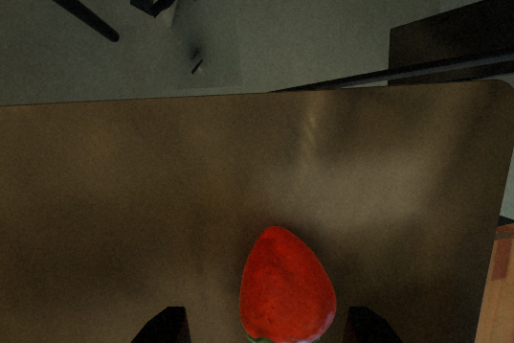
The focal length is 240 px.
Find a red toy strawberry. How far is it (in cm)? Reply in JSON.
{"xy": [296, 308], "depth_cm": 8.3}
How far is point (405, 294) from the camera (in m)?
0.136
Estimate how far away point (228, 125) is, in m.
0.099
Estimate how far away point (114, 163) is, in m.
0.096
